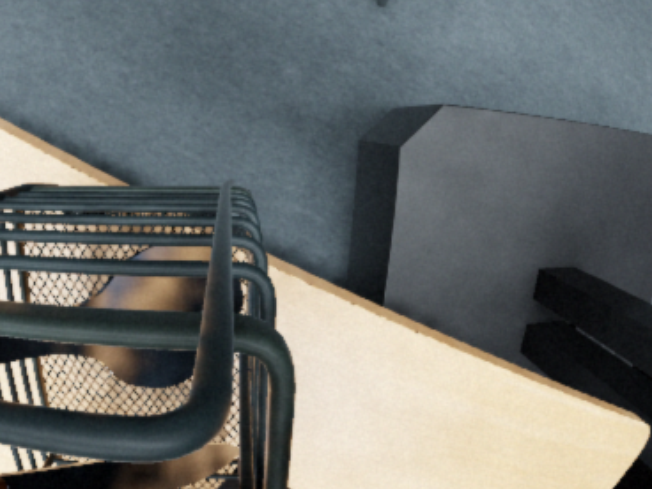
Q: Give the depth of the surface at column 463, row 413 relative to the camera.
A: around 21.8 cm
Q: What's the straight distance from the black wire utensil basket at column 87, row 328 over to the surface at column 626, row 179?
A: around 85.5 cm
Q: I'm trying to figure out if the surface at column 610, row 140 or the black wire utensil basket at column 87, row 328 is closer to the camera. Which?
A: the black wire utensil basket at column 87, row 328
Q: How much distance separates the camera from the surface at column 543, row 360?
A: around 65.4 cm
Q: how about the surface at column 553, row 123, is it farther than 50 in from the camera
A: no
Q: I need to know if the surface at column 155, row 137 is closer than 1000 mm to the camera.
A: yes
